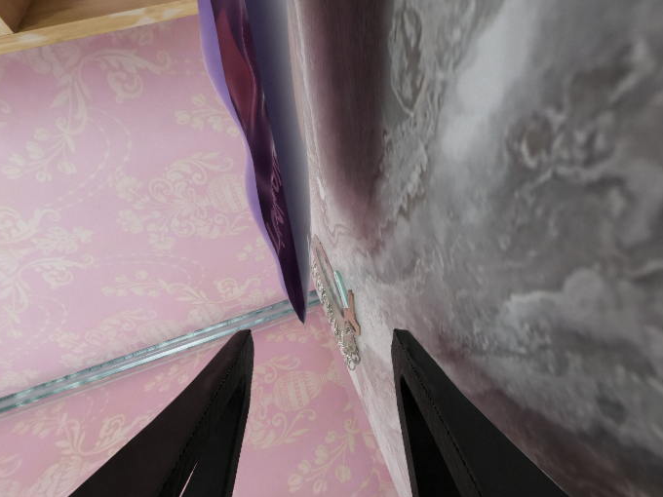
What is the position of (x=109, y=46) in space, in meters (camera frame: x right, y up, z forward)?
(-0.319, 0.291, 0.392)

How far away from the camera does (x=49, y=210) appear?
1.550 ft

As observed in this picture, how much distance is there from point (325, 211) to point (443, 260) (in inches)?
6.50

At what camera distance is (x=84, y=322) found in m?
0.60

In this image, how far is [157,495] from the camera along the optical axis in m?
0.05

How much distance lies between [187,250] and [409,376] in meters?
0.60

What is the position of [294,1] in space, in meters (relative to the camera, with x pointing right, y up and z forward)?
(-0.018, 0.122, 0.138)

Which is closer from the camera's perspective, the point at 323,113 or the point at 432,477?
the point at 432,477

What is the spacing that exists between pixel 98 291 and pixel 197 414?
0.68 meters

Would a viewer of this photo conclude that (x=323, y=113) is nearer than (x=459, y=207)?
No

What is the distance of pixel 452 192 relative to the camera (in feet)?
0.23

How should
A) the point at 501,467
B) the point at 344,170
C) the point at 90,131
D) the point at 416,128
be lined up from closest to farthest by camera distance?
the point at 501,467
the point at 416,128
the point at 344,170
the point at 90,131

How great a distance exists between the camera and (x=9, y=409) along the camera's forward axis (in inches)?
24.69

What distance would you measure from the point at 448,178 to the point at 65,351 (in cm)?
86.3

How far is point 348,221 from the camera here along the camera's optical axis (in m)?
0.17

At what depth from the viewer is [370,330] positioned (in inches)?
8.52

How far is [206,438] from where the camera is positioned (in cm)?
6.4
